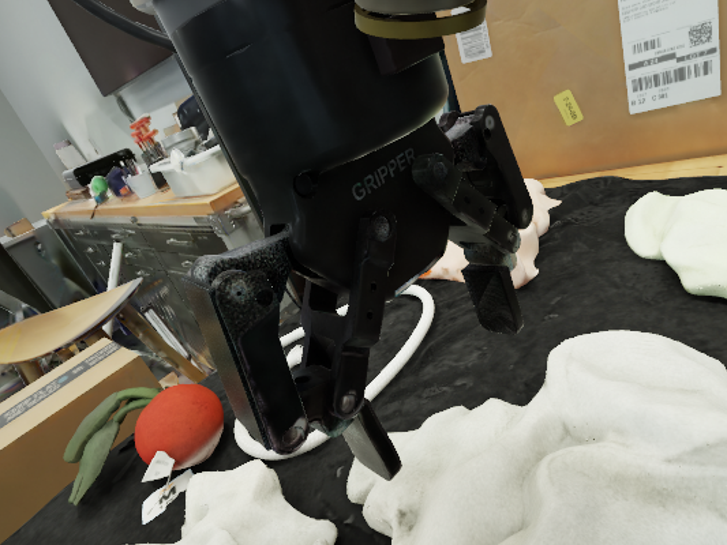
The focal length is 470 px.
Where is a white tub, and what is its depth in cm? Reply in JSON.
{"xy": [206, 162], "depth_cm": 116.1}
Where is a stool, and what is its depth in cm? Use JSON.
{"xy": [59, 326], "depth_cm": 130.9}
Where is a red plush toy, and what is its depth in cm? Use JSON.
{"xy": [183, 432], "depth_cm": 40.5}
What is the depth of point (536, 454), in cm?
27.5
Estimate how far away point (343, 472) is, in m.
0.37
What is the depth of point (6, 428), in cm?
79.4
